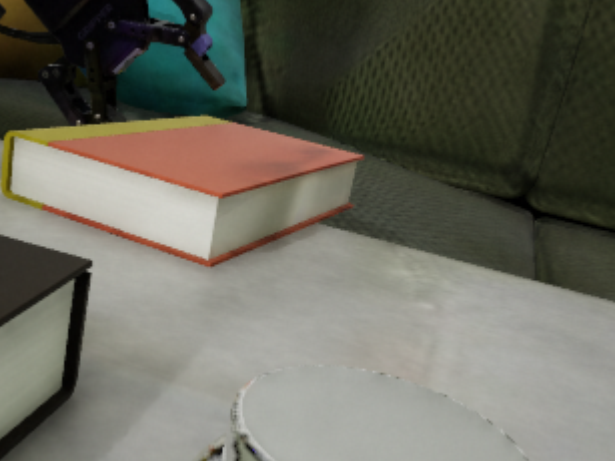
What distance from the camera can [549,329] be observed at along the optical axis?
0.453 m

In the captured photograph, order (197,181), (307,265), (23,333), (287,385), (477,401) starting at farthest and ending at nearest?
(307,265)
(197,181)
(477,401)
(23,333)
(287,385)

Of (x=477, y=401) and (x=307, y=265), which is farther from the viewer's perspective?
(x=307, y=265)

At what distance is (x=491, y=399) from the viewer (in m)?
0.343

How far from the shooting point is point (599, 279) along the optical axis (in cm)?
90.1

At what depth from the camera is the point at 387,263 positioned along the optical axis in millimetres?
514

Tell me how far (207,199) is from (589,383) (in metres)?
0.211

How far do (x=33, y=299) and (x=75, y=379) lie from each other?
0.057 meters

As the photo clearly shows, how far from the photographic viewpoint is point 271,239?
1.646ft

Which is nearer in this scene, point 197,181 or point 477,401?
point 477,401

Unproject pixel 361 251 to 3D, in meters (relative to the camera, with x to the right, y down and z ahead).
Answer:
(0.035, 0.014, 0.529)

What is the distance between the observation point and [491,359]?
389 mm

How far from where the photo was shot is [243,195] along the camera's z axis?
0.454 m

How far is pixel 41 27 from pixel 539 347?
85.4 cm

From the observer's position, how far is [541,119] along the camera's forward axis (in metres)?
1.105

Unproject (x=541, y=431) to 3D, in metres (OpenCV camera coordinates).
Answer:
(0.093, 0.081, 0.324)

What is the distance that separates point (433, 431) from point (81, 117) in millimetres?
538
